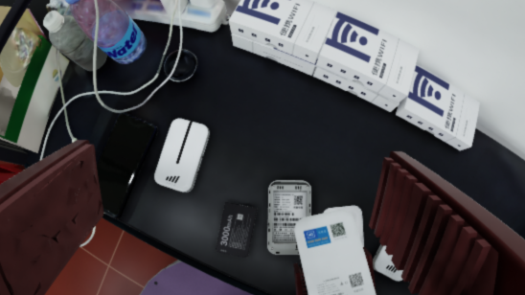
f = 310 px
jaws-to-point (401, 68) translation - right: 23 centimeters, up: 3 centimeters, forward: 34 centimeters
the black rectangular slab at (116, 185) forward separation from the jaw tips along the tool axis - 35 centimeters
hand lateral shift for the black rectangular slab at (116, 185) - left: 20 centimeters
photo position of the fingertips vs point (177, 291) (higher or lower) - higher
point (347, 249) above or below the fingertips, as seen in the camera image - below
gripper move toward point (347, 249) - right: 10 centimeters, down: 14 centimeters, forward: 16 centimeters
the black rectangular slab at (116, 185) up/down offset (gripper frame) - down: 16 centimeters
